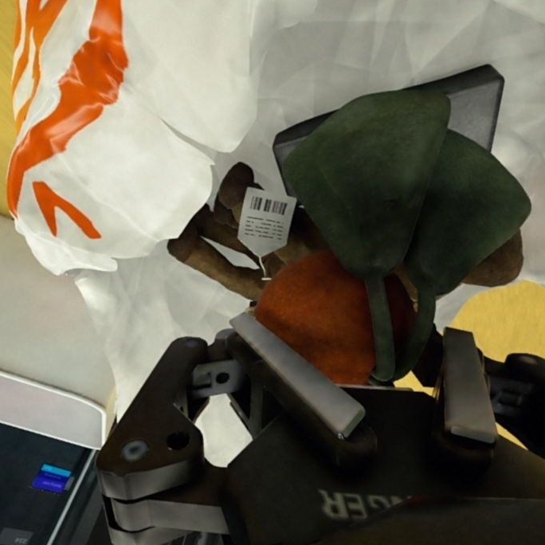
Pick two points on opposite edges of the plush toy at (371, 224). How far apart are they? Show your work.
Actual size ≈ 9.3 cm
Endpoints: (287, 156), (452, 289)
Size in the image = √((452 - 287)² + (289 - 156)²) = 212 px
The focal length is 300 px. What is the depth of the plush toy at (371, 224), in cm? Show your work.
Depth = focal length × actual size / size in the image = 300 × 9.3 / 212 = 13.2 cm
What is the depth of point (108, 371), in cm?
30.7
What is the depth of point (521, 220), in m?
0.139
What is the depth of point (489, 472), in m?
0.068
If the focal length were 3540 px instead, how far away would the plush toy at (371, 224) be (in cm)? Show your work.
Depth = focal length × actual size / size in the image = 3540 × 9.3 / 212 = 155.3 cm
